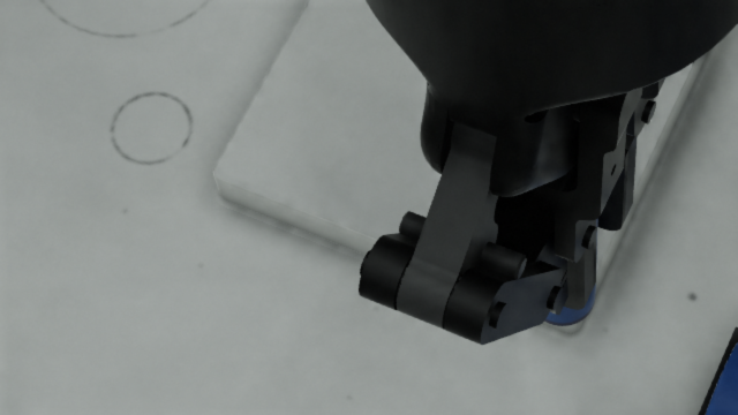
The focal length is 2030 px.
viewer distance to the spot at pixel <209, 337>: 536 mm.
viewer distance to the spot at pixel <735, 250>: 534 mm.
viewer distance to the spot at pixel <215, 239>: 549 mm.
